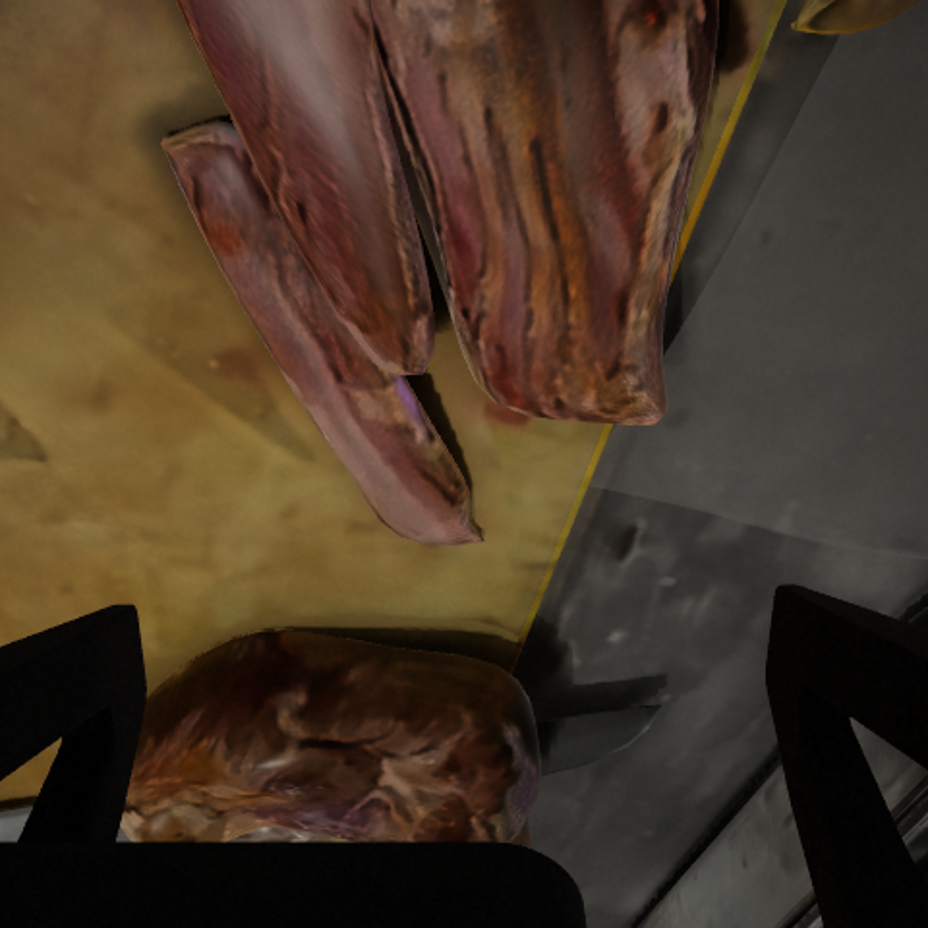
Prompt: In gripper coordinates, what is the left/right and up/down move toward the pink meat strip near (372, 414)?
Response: left: 0.025 m, down: 0.046 m

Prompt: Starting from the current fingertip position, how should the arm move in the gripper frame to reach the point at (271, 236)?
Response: left: 0.048 m, up: 0.008 m, forward: 0.179 m

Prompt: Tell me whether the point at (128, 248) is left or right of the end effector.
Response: left

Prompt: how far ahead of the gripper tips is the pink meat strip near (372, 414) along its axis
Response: 0.192 m

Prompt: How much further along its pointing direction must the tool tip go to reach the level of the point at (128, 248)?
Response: 0.191 m

